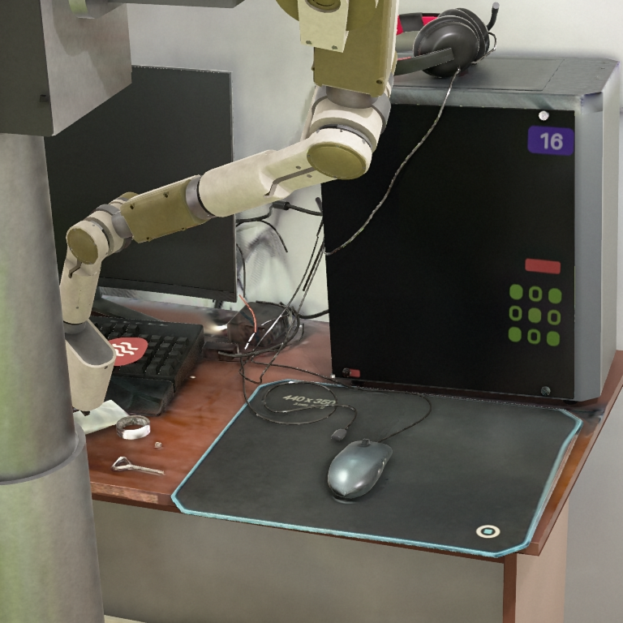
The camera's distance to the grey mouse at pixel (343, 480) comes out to 1.85 m.
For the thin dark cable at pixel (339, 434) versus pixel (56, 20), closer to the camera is pixel (56, 20).
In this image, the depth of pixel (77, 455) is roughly 1.55 m.
